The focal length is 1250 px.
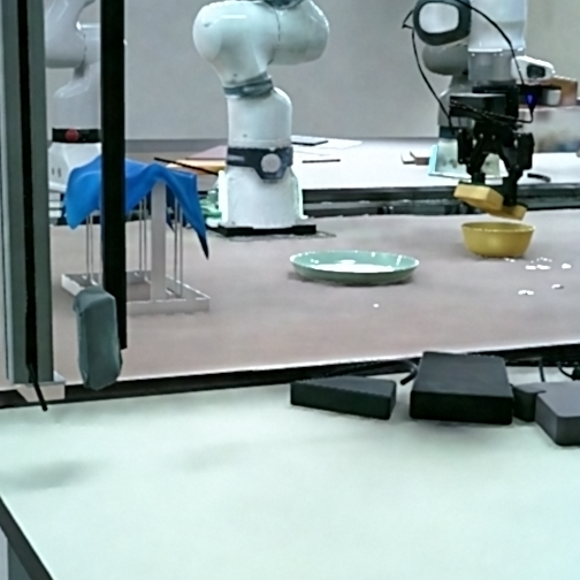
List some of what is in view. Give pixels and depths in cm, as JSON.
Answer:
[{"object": "black adapter", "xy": [359, 402], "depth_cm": 107.8}, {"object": "plate", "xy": [381, 266], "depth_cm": 188.4}, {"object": "small yellow dish", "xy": [496, 236], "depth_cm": 199.7}, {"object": "white wire rack", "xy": [190, 303], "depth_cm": 152.8}, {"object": "big adapter", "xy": [443, 386], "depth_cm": 109.0}]

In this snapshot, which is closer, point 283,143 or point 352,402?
point 352,402

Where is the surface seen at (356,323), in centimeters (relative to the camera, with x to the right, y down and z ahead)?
(7.8, 4.0, 148.6)

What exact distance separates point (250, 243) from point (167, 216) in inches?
17.20

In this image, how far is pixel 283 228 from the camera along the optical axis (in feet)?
7.24

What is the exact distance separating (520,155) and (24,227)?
1.07 m

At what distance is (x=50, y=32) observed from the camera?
9.505 ft

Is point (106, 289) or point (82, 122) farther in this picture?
point (82, 122)

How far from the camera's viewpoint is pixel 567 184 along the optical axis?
11.201 feet

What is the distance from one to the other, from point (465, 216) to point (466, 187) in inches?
22.59

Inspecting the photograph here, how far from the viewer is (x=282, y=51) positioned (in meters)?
2.17

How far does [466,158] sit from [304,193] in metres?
1.08

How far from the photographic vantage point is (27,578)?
1.02 metres

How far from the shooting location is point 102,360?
2.959 feet

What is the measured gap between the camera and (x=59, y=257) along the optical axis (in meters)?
1.94

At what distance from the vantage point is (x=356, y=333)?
1.44m

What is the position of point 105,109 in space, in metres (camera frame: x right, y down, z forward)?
(-0.134, -0.131, 0.909)

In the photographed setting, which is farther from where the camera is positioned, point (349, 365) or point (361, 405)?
point (349, 365)
